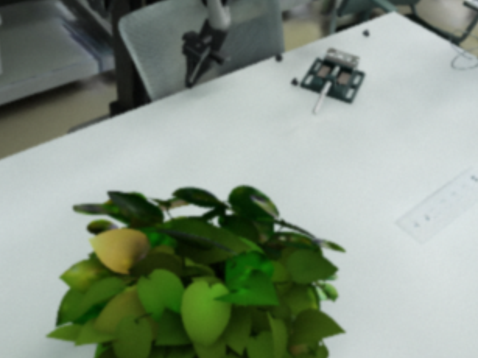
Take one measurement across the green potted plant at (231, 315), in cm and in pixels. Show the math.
Physical size ≈ 29.3 cm
Edge pixels: (57, 315), (329, 315)
Size in pixels = 329 − 57 = 272 px
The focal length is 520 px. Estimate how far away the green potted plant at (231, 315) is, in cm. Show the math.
Distance from the camera = focal length × physical size / size in pixels = 520 × 29.3 / 272 = 56.0 cm
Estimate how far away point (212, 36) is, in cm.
108.3
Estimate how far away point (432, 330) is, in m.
0.843
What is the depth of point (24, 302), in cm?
77.6
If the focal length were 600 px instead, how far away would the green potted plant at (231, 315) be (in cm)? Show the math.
Distance from the camera = focal length × physical size / size in pixels = 600 × 29.3 / 272 = 64.6 cm
